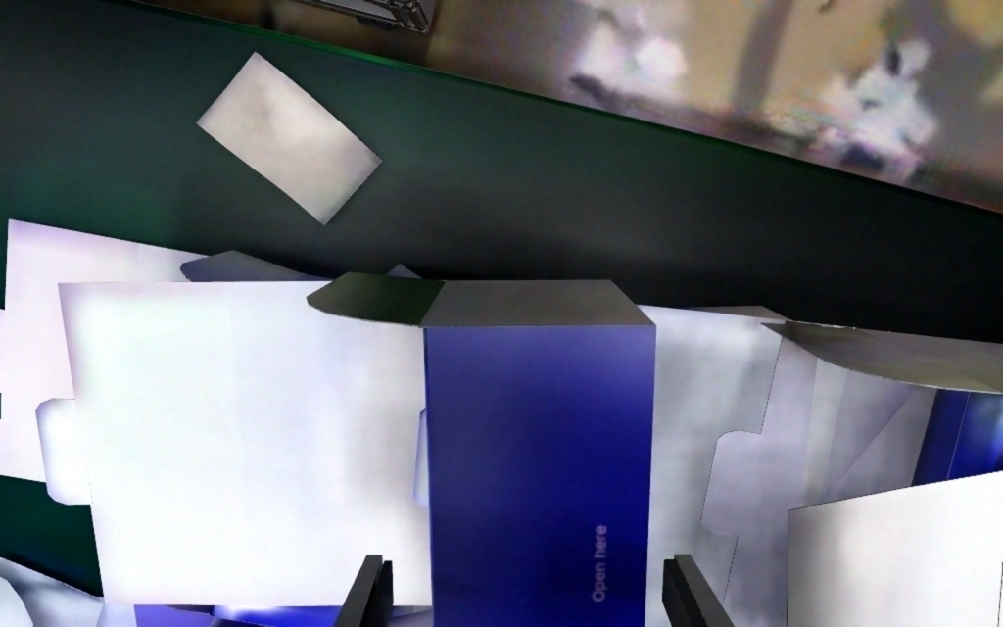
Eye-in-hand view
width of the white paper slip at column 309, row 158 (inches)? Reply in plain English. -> The width across the white paper slip at column 309, row 158 works out to 1.6 inches.
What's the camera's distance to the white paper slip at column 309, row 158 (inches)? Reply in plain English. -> The white paper slip at column 309, row 158 lies at roughly 11.5 inches from the camera.
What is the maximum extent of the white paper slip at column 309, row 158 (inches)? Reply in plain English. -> The estimated length of the white paper slip at column 309, row 158 is 2.7 inches.
